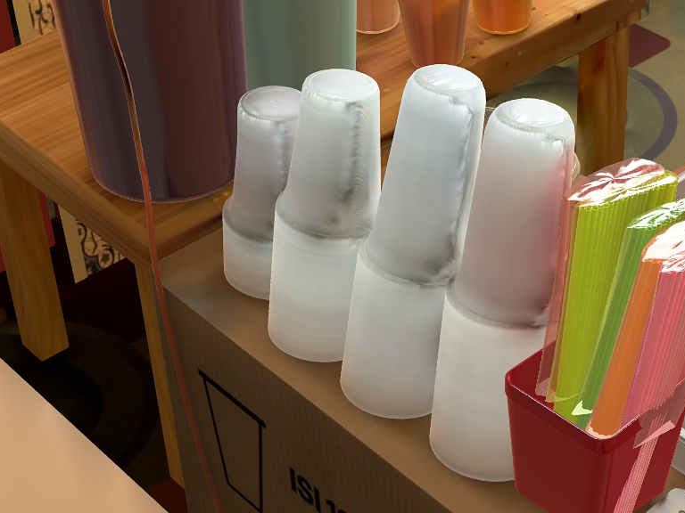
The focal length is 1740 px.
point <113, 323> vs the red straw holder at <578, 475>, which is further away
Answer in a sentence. Point <113, 323> is further away.
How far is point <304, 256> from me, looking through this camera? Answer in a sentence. I'd say 1.36 metres.
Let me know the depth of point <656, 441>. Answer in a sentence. It's about 1.22 metres away.
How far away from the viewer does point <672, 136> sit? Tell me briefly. Looks like 2.16 metres.
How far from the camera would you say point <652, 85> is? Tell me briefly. Around 2.25 metres.
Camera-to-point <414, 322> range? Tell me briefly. Looks like 1.30 metres.
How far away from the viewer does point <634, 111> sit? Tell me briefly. 2.21 metres.
